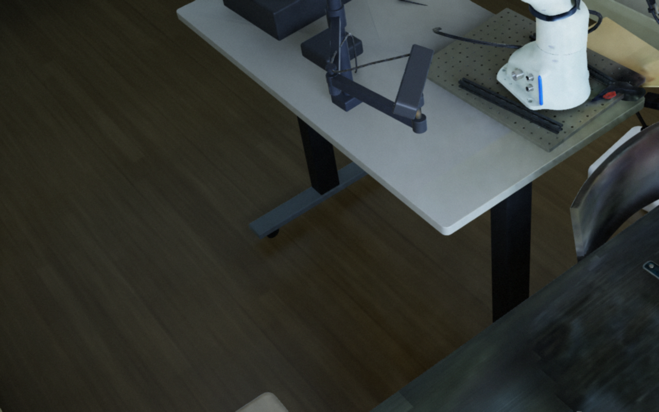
The 3D distance between point (500, 408) and point (358, 45) comes to 1.1 m.
Of point (397, 66) and point (358, 212), nearest the camera position is point (397, 66).
Of point (146, 337) and point (439, 153), the more remote from the camera is point (146, 337).
The range from the camera to point (500, 408) is 1.6 m.
Measured from the camera, point (363, 69) is 2.3 m away.
